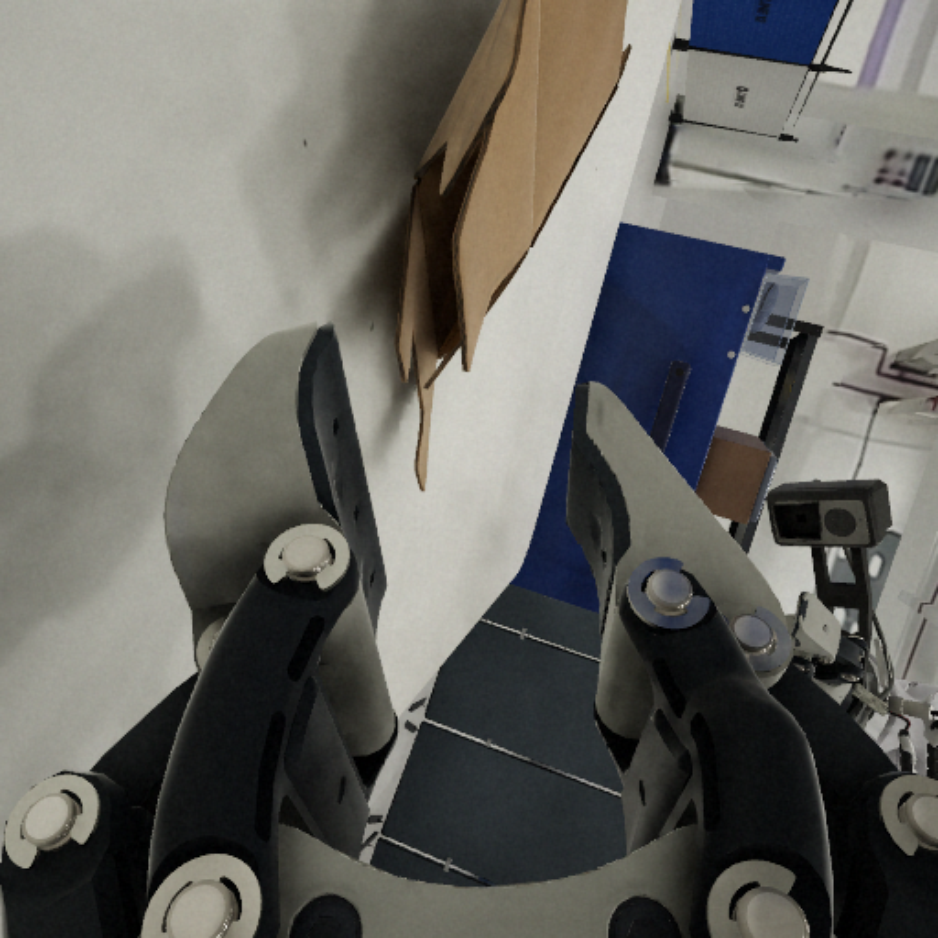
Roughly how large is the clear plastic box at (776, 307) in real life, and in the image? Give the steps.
Actual size ≈ 8.7 cm
Opposite edges: (759, 360), (787, 275)
Size in the image = √((787 - 759)² + (360 - 275)²) = 89 px
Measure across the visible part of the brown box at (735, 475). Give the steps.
Actual size ≈ 6.1 cm
Opposite edges: (703, 465), (760, 483)
Size in the image = √((760 - 703)² + (483 - 465)²) = 60 px
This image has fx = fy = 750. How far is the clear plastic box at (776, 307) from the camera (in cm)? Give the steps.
Depth = focal length · actual size / size in the image = 750 · 8.7 / 89 = 73.3 cm
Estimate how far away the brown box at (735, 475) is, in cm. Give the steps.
Depth = focal length · actual size / size in the image = 750 · 6.1 / 60 = 76.2 cm
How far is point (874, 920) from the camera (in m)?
0.067
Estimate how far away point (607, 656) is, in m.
0.095
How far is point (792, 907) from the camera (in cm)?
5.6
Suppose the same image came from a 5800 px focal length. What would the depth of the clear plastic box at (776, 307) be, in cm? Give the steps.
Depth = focal length · actual size / size in the image = 5800 · 8.7 / 89 = 567.0 cm
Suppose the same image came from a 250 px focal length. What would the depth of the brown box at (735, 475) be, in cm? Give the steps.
Depth = focal length · actual size / size in the image = 250 · 6.1 / 60 = 25.4 cm
